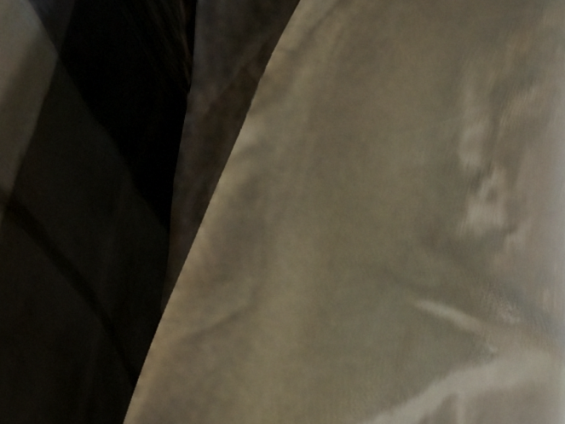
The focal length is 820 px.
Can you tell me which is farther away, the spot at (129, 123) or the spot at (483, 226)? The spot at (129, 123).
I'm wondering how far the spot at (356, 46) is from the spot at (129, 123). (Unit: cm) 16.4 cm.
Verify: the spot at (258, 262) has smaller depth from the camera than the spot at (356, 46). Yes.
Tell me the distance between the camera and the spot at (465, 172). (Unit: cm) 27.3 cm.
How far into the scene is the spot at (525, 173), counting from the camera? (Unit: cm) 30.0 cm.
